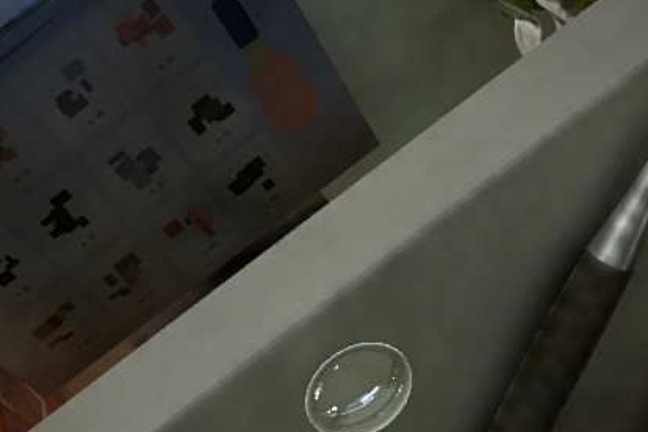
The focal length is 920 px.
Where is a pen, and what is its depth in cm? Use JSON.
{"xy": [551, 349], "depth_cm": 16.8}
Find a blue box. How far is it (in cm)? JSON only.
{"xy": [82, 224], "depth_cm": 37.2}
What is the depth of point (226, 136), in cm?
37.6
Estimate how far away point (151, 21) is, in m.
0.336
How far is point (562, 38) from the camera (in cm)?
15.7
